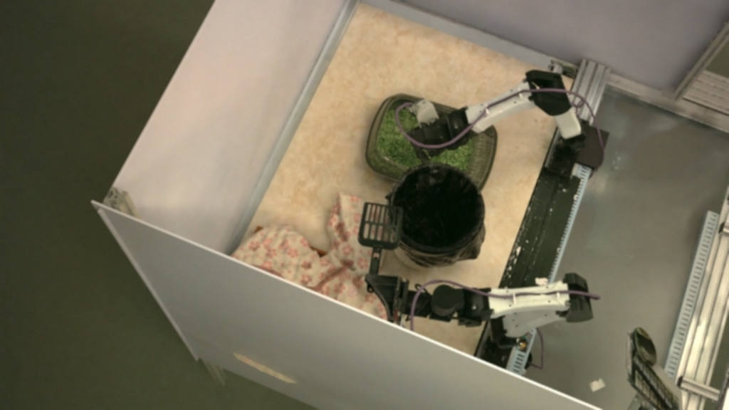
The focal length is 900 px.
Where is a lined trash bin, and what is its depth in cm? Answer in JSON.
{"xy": [428, 242], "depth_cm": 248.1}
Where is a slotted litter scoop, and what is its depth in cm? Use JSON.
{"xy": [387, 245], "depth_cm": 210.5}
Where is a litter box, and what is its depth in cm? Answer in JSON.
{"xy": [389, 169], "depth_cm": 251.2}
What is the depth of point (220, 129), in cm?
199.5
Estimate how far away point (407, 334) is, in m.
1.449
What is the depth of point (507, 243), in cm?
253.5
